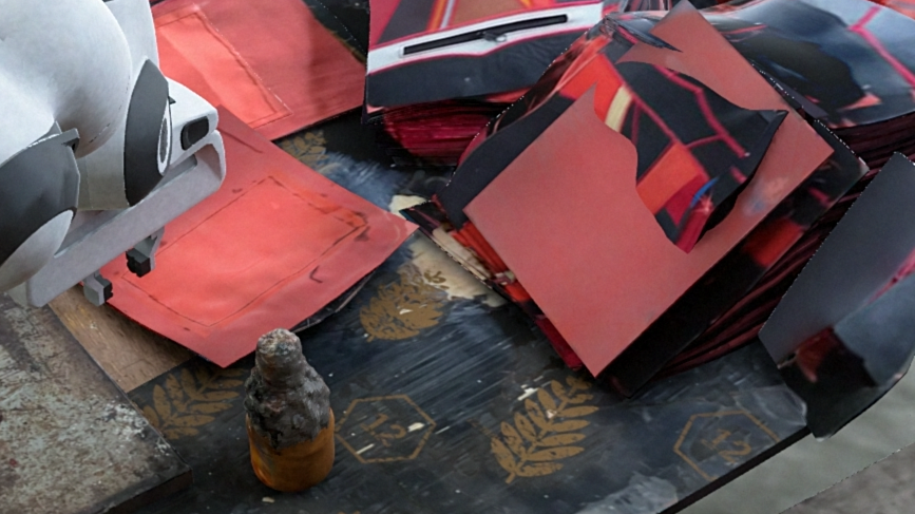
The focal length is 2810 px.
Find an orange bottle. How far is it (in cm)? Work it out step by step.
Location: (284, 407)
Edges: (246, 424), (332, 412)
Size in the image = √((332 − 246)² + (424 − 412)²) = 87 px
Real size ≈ 6.3 cm
Depth = focal length × real size / size in the image = 2810 × 6.3 / 87 = 203.5 cm
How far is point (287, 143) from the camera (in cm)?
234.1
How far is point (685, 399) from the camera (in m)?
2.099
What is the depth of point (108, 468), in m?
2.051
